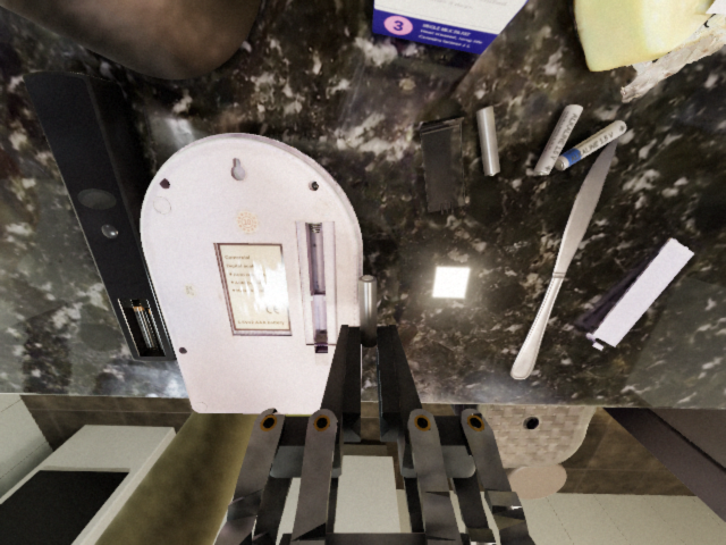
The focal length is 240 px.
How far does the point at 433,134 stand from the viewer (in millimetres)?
173

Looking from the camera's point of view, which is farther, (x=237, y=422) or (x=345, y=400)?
(x=237, y=422)

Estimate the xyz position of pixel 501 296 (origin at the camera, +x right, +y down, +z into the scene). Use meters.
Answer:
(0.127, 0.022, 0.219)

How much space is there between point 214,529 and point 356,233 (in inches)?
21.78

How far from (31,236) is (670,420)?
36.97 inches

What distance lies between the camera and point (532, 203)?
191 mm

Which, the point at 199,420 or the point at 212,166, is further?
the point at 199,420

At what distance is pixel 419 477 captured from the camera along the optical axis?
0.244 ft

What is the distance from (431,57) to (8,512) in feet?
6.884

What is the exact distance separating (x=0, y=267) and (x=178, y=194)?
0.211 m

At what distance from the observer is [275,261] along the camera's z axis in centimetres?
17.2

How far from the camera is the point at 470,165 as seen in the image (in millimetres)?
181

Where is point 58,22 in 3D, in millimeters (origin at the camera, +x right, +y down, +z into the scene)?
(-129, -106, 102)

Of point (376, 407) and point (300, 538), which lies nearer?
point (300, 538)

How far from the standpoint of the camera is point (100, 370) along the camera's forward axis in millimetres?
249

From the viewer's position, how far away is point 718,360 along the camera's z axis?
0.800 ft

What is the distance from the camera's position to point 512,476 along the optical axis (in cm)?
108.2
